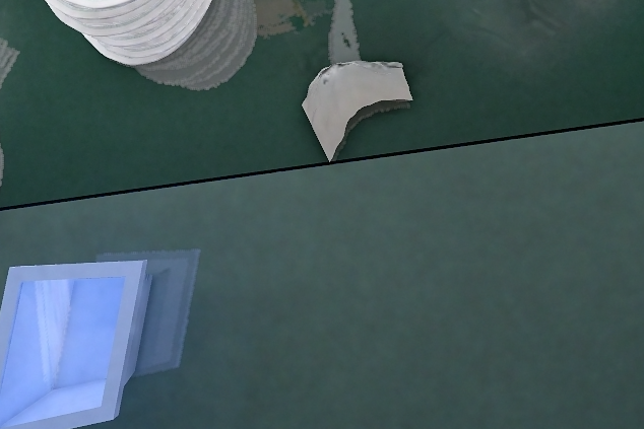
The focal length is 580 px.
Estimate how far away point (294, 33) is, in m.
0.665
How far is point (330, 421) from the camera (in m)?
0.625
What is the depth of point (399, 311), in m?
0.630
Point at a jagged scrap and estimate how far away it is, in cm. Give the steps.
Location: (345, 88)
Edges: (311, 126), (397, 61)
Size in the image = √((397 − 311)² + (126 − 61)²) = 108 px
Actual size ≈ 12.2 cm
Depth = focal length × actual size ÷ size in the image = 580 × 12.2 ÷ 108 = 65.5 cm
